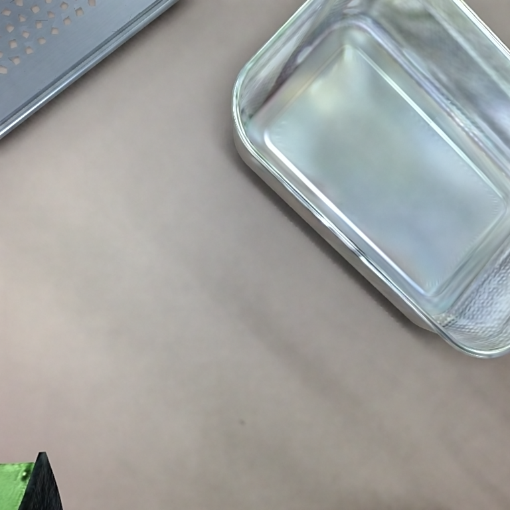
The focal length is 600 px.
the spot at pixel (x=188, y=36) forward distance from tips along the gripper's pointing direction: 26.3cm.
remaining stroke from the fingertips to the spot at pixel (x=358, y=82): 26.9cm.
fingertip line-up move for the spot at pixel (x=188, y=36): 4.3cm to the left, 2.2cm up.
